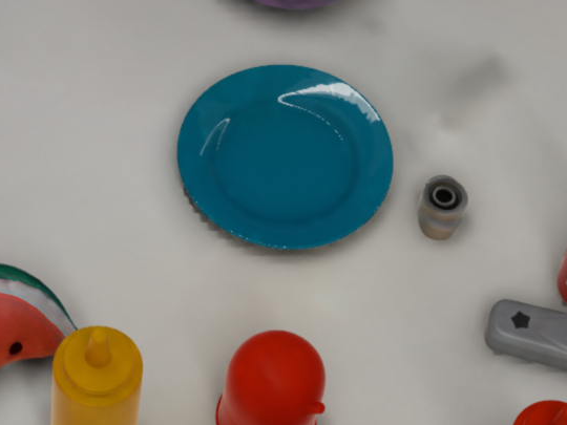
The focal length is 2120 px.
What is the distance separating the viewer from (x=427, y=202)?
0.95m

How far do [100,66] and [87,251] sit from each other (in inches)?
3.91

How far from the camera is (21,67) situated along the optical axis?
3.249ft

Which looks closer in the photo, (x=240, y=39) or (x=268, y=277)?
(x=268, y=277)

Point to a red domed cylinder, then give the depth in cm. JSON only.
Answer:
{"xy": [279, 373], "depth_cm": 85.5}

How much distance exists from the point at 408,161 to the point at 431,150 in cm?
1.2

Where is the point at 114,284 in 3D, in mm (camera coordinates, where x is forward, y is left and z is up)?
(938, 74, -32)

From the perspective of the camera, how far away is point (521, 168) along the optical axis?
0.99 metres

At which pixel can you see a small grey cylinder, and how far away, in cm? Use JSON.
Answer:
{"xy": [445, 198], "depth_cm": 96.4}

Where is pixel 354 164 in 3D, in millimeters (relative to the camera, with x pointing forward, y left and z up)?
(977, -33, 22)

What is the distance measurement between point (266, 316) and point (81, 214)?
0.10m

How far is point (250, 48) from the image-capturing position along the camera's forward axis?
1009 mm

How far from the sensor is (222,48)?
1007mm

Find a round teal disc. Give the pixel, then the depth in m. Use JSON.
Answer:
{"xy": [315, 129], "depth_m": 0.986}

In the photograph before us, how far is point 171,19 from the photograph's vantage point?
1.01m

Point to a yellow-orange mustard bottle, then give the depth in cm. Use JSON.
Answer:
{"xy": [81, 402], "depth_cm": 81.2}

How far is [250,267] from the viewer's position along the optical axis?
949mm

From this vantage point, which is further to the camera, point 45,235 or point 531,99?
point 531,99

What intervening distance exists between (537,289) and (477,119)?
93mm

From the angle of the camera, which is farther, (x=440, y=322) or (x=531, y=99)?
(x=531, y=99)

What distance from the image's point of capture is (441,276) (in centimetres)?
95.7
